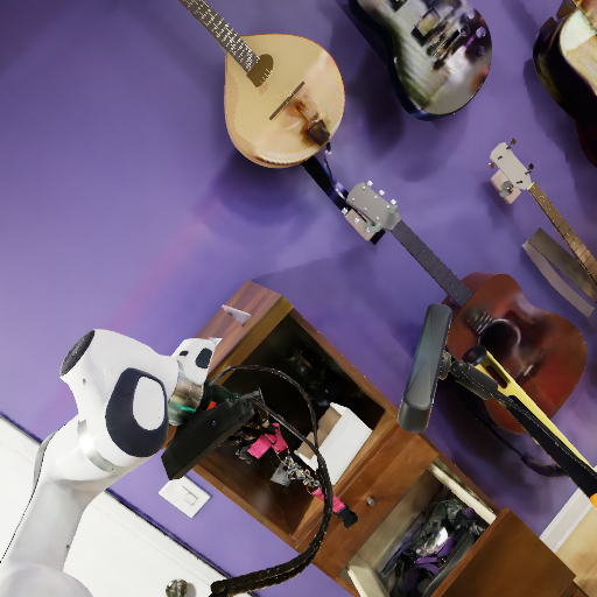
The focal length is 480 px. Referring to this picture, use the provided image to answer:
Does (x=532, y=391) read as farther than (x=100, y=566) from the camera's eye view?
Yes

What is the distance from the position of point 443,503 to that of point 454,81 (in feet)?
3.498

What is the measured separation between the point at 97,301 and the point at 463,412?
3.814 ft

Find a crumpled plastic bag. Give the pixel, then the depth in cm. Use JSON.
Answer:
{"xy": [457, 522], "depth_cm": 106.8}

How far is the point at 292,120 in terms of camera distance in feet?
3.995

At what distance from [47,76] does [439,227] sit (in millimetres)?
1120

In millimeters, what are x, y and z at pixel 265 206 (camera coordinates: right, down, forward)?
(-91, -251, 1319)

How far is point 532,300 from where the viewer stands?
1.593m

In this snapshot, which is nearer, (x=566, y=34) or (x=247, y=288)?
(x=247, y=288)

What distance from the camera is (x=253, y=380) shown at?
4.411ft

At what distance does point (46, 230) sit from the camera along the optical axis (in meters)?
1.180

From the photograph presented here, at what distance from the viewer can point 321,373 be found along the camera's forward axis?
50.88 inches

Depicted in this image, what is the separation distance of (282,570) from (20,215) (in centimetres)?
105.7

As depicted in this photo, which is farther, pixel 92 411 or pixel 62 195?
pixel 62 195

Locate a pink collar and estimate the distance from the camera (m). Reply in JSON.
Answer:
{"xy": [259, 450], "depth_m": 0.803}

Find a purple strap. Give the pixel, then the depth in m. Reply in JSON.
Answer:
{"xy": [419, 563], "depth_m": 1.099}

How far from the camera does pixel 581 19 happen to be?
4.432 ft

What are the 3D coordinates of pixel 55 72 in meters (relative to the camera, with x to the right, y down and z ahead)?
(-0.579, -0.537, 1.147)

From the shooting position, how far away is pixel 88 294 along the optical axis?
122.2cm

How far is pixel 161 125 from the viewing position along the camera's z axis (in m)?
1.224
